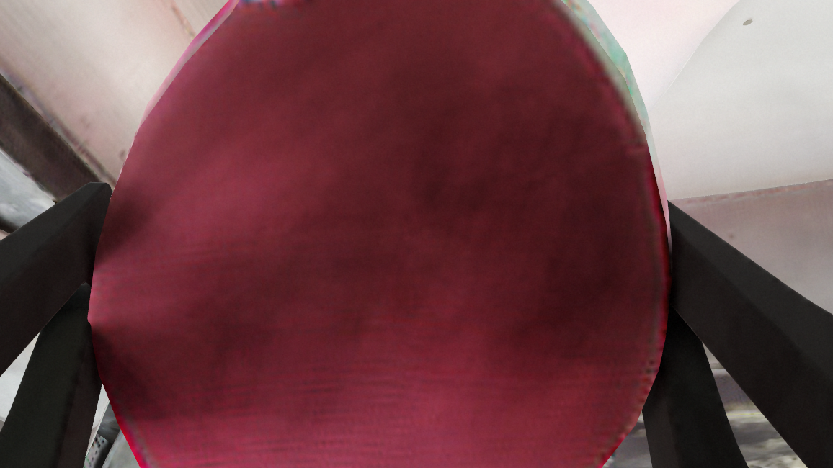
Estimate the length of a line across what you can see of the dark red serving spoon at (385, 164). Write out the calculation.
True size: about 6.9 cm
Endpoints: (174, 65), (670, 298)
Apparent size = sqrt((670 - 174)^2 + (298 - 65)^2) = 548 px
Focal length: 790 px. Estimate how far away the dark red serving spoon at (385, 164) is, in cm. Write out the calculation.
Depth = focal length * true size / apparent size = 790 * 6.9 / 548 = 9.9 cm
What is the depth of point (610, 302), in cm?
10.2
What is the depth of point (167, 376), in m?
0.111
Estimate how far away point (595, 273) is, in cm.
10.2
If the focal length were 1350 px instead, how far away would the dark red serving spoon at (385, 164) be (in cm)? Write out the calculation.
Depth = focal length * true size / apparent size = 1350 * 6.9 / 548 = 17.0 cm
